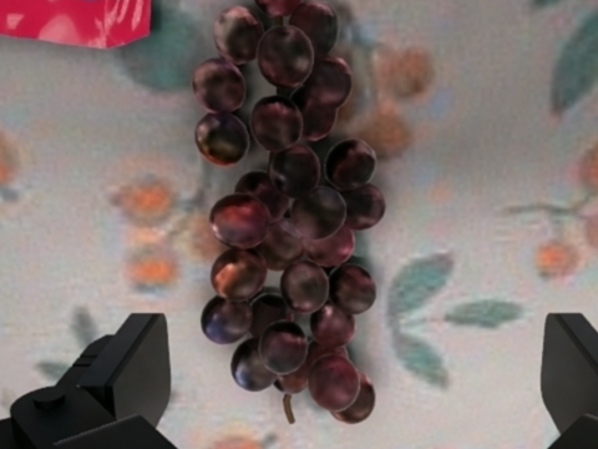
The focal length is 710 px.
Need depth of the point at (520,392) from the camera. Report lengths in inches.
11.2
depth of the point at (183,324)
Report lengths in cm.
28.4
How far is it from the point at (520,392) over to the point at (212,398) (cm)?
12.6
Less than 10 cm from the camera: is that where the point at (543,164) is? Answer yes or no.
No
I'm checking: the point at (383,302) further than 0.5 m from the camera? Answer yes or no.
No
